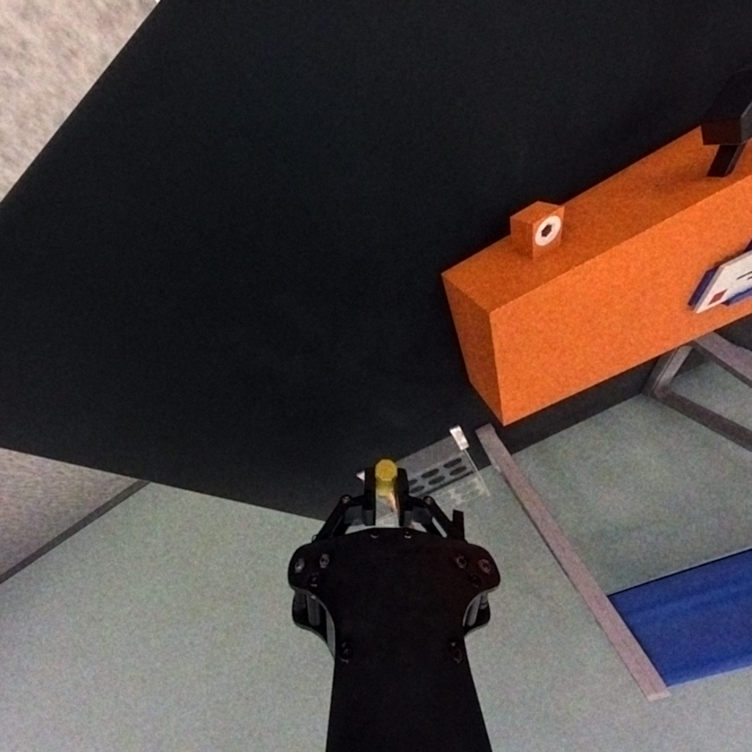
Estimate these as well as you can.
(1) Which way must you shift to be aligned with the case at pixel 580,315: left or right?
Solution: right
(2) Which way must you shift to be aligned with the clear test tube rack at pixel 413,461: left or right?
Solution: right
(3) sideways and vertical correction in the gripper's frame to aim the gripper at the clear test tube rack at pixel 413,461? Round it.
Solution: You'd move 5 centimeters right and 11 centimeters down.
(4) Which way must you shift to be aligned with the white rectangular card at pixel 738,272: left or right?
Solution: right
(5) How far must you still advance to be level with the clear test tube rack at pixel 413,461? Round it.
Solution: Close to 16 centimeters.
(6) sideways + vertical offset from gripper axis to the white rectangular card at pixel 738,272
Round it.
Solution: Shift 23 centimeters right and 14 centimeters up.
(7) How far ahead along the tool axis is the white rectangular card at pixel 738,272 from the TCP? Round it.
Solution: Roughly 3 centimeters ahead of the tips.
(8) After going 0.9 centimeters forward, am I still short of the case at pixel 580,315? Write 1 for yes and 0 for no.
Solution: 1
